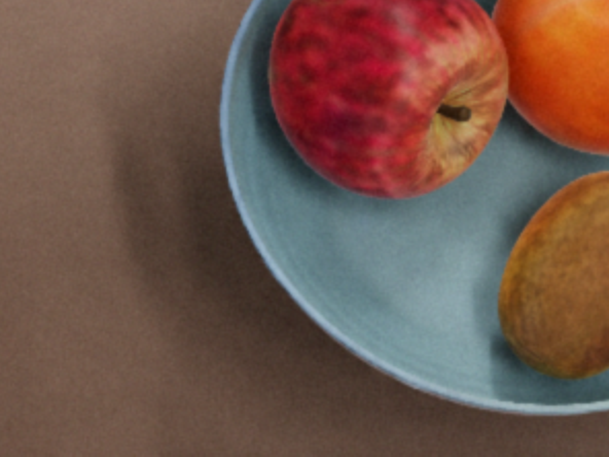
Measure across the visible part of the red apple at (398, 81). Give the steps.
Real span ≈ 7.5 cm
Edges: (269, 81), (507, 81)
Span in pixels = 507 − 269 = 238 px
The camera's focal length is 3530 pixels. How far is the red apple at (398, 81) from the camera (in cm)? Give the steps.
Distance = focal length × real span ÷ span in pixels = 3530 × 7.5 ÷ 238 = 111.2 cm
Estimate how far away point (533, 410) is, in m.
1.07
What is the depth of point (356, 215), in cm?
113.1
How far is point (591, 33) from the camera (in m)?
1.10
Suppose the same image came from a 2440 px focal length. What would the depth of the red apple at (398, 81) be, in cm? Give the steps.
Distance = focal length × real span ÷ span in pixels = 2440 × 7.5 ÷ 238 = 76.9 cm
